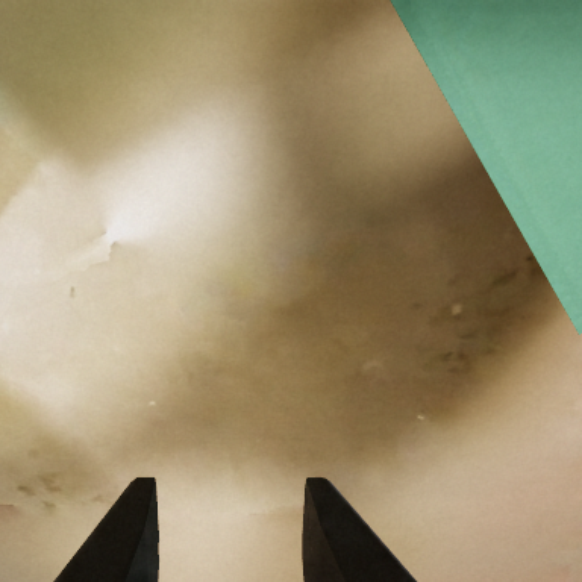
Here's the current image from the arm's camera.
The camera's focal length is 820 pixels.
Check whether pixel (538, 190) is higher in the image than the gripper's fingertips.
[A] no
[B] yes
B
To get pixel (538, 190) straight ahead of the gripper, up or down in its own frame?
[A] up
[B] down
B
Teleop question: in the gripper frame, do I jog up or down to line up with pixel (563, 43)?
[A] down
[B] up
B
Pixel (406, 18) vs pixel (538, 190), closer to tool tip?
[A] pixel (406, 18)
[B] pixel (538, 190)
A
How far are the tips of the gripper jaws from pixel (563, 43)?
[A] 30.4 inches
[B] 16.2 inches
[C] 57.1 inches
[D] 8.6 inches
D
